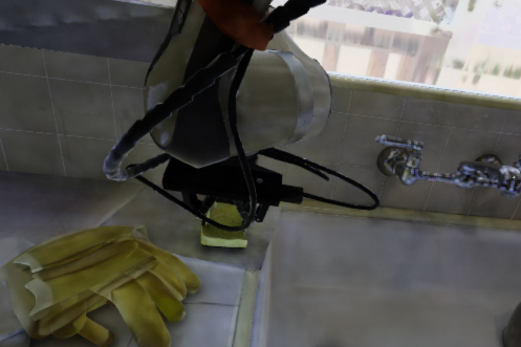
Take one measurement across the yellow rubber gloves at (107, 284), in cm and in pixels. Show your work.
Actual span: about 23.3 cm
Opposite edges: (5, 265), (183, 299)
Span in pixels = sqrt((183 - 5)^2 + (299 - 265)^2) = 181 px
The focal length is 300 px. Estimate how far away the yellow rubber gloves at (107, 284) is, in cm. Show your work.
Distance from the camera = focal length * actual span / span in pixels = 300 * 23.3 / 181 = 38.6 cm
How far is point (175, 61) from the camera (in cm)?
21.4
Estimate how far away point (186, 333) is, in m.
0.36
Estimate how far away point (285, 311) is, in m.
0.61
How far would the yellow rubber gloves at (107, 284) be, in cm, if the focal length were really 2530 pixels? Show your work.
Distance from the camera = focal length * actual span / span in pixels = 2530 * 23.3 / 181 = 325.7 cm
